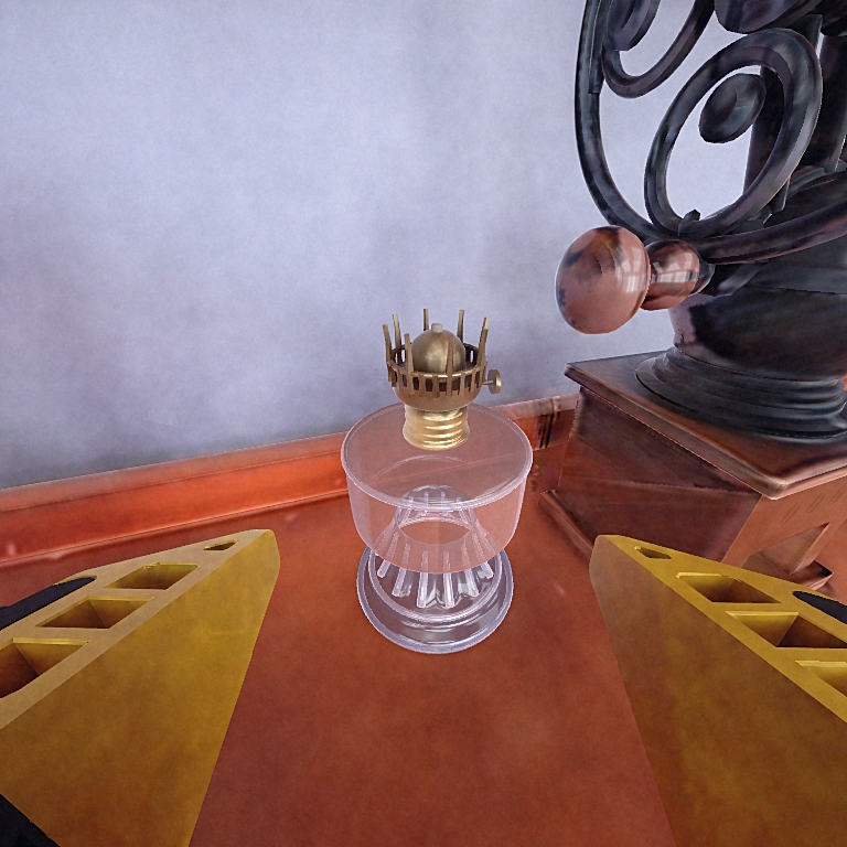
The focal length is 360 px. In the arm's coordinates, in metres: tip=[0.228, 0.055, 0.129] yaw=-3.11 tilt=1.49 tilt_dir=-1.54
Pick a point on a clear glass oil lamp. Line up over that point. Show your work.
Clear glass oil lamp: pixel (422, 534)
Where the gripper would land: (430, 680)
Offset right in the image: about -0.003 m
Offset up in the image: about 0.011 m
Image right, in the arm's axes = (cos(yaw), sin(yaw)) = (cos(-3.11), sin(-3.11)) = (-1.000, -0.032)
Image up, in the arm's axes = (-sin(yaw), cos(yaw)) = (0.032, -1.000)
Move = offset right * image right + offset up * image up = -0.003 * (-1.000, -0.032) + 0.011 * (0.032, -1.000) = (0.003, -0.011) m
New position = tip + move = (0.228, 0.055) + (0.003, -0.011) = (0.231, 0.044) m
Distance to move = sqrt(0.003^2 + (-0.011)^2) = 0.011 m
Already lined up (within 0.02 m)? 0.011 < 0.02, so yes
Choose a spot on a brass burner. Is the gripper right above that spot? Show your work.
Brass burner: pixel (431, 393)
Where the gripper would land: (430, 680)
Offset right in the image: about 0.000 m
Offset up in the image: about 0.030 m
Image right, in the arm's axes = (cos(yaw), sin(yaw)) = (cos(-3.11), sin(-3.11)) = (-1.000, -0.032)
Image up, in the arm's axes = (-sin(yaw), cos(yaw)) = (0.032, -1.000)
Move = offset right * image right + offset up * image up = 0.000 * (-1.000, -0.032) + 0.030 * (0.032, -1.000) = (0.001, -0.030) m
New position = tip + move = (0.228, 0.055) + (0.001, -0.030) = (0.229, 0.025) m
Distance to move = sqrt(0.001^2 + (-0.030)^2) = 0.030 m
Lined up (within 0.02 m)? 0.030 >= 0.02, so no
